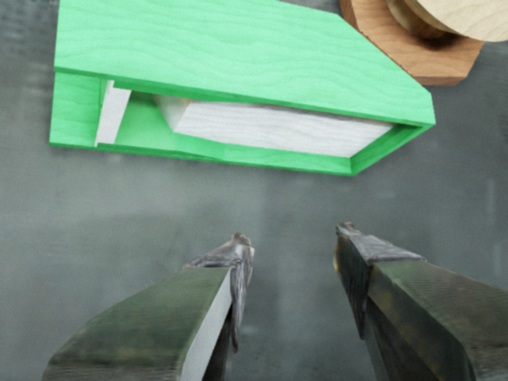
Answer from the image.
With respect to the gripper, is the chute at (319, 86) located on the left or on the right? Confirmed: right.
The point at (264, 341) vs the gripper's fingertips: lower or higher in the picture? In the picture, the point at (264, 341) appears lower than the gripper's fingertips.
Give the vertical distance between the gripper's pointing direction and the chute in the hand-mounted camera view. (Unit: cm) Moving 2.8cm up aligns it.
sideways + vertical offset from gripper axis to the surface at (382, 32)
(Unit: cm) Slide 5.4cm to the right and 2.2cm up.
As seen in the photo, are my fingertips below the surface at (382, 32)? Yes.
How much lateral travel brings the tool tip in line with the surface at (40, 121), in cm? Close to 9.4cm to the left.
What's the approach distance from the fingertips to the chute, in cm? It's 5.3cm.
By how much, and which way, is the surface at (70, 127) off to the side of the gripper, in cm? I'd say 8.2cm to the left.
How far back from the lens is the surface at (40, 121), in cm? Approximately 20.4cm.
